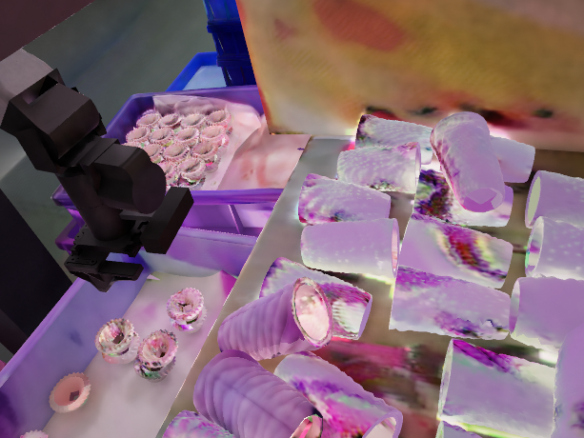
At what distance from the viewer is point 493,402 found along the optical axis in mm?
288

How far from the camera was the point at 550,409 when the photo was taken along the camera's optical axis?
0.919 ft

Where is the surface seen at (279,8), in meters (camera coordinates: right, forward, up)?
(-0.013, 0.483, 0.220)

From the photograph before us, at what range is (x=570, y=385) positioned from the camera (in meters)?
0.23

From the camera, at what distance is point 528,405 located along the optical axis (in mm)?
283

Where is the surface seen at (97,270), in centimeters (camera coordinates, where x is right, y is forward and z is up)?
(-24.1, 56.7, -6.4)

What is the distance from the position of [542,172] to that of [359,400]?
0.853 feet

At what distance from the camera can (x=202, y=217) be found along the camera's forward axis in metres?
0.88

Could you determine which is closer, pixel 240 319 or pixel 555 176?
pixel 240 319

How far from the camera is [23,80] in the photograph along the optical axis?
449mm

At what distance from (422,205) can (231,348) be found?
21.4cm

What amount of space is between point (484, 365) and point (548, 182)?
0.19 metres

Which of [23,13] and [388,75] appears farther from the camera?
[388,75]

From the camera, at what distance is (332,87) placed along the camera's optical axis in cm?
53.3

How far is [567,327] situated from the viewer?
0.25m

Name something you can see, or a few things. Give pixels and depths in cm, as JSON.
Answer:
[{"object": "purple ribbed cylinder", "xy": [268, 407], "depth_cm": 28.3}]

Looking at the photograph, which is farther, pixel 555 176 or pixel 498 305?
pixel 555 176

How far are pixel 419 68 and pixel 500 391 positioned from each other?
1.081ft
